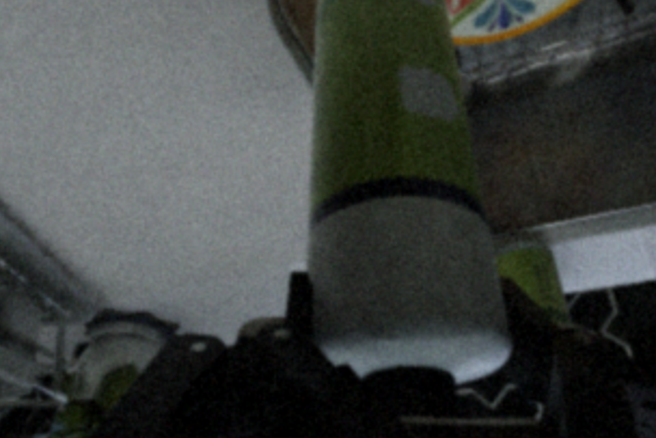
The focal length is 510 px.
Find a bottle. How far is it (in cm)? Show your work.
Position in the image: (380, 50)
Edge pixels: (310, 185), (474, 153)
Size in pixels = sqrt((474 - 310)^2 + (185 - 153)^2) = 167 px
Actual size ≈ 5.6 cm
Distance from the camera = focal length * actual size / size in pixels = 510 * 5.6 / 167 = 17.1 cm
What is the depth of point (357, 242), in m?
0.144
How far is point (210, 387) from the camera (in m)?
0.110
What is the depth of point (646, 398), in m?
0.117
